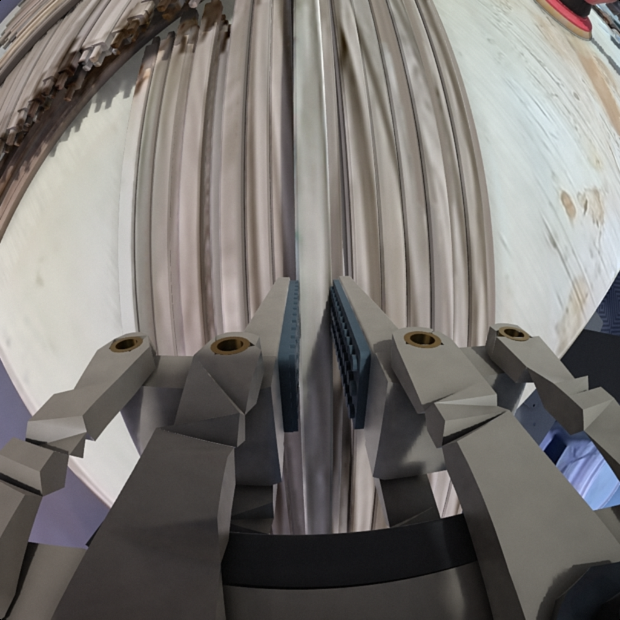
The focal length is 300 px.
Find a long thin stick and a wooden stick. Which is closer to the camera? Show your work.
Long thin stick: at (306, 187), depth ≈ 9.9 cm
Wooden stick: at (408, 42), depth ≈ 12.4 cm
Compare the depths: 9.9 < 12.4
Closer to the camera: long thin stick
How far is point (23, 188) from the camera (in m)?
0.15
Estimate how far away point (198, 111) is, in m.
0.14
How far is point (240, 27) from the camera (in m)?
0.12
